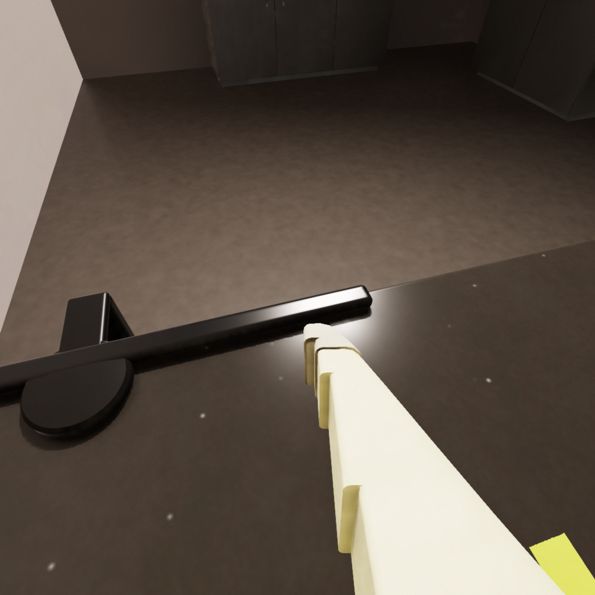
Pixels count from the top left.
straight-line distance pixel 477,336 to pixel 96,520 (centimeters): 15.4
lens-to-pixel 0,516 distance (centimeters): 10.9
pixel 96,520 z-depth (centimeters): 10.8
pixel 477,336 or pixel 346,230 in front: pixel 477,336
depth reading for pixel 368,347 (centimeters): 14.9
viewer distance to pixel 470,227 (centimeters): 137.9
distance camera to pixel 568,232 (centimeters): 135.2
